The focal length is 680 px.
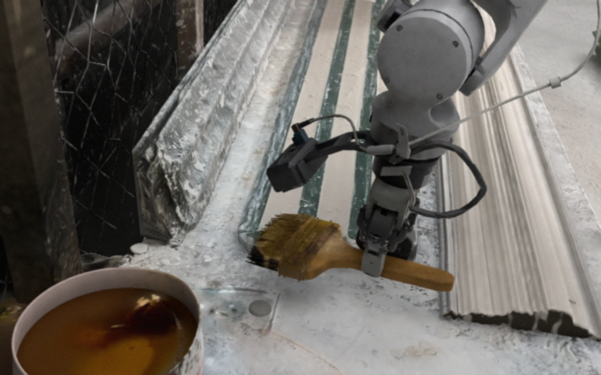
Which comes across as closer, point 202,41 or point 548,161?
point 548,161

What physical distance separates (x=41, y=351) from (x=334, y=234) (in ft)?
1.053

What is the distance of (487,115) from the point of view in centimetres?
118.3

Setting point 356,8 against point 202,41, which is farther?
point 356,8

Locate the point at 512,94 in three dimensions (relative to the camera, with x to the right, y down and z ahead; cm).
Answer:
(40.3, -17.7, 129.7)

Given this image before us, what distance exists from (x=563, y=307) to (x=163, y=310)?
42.1 cm

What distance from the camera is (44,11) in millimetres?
984

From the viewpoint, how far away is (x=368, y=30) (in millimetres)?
1568

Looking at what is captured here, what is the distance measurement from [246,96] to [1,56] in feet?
2.097

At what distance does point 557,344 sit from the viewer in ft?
2.400

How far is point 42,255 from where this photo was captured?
2.390 ft

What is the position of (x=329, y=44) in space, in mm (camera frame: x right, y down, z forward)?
(62, -312, 1484)

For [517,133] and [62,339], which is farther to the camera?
[517,133]

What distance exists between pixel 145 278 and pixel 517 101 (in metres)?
0.848

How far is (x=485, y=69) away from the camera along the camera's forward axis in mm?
564

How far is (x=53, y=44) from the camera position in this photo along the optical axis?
3.348 feet

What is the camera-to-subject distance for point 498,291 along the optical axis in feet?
2.546
